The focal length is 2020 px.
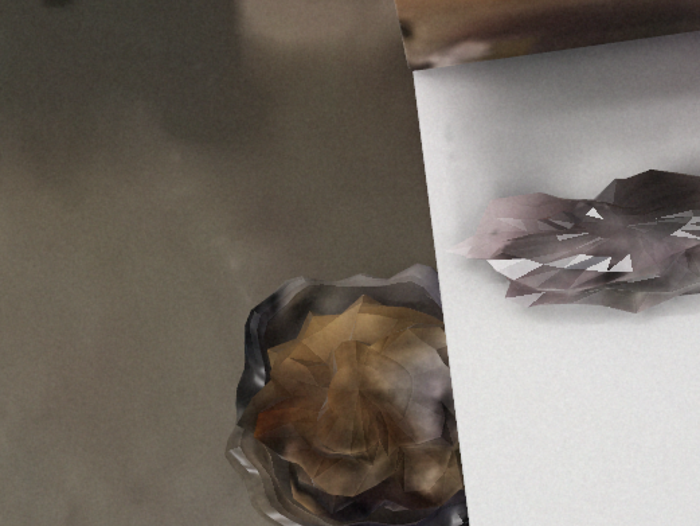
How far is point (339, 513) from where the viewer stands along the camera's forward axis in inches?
52.41

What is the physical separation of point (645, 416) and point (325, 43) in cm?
95.1

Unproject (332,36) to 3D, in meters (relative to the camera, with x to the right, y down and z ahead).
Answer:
(-0.015, -0.192, 1.731)

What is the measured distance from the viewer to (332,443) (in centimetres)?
126.0

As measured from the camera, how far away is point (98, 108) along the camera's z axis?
1733 mm

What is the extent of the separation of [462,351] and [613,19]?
0.157 m

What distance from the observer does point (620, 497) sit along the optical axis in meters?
0.812

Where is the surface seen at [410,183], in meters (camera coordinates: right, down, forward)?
(0.050, -0.066, 1.673)

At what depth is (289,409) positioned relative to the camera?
4.255 ft

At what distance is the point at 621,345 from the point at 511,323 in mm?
47

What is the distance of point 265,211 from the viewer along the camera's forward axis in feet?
5.511

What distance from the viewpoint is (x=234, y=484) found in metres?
1.597

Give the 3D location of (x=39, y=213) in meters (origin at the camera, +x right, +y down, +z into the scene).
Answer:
(-0.258, -0.041, 1.704)

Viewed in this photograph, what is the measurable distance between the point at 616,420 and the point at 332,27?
0.956 metres

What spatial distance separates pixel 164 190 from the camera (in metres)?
1.698

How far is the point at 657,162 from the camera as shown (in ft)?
2.832
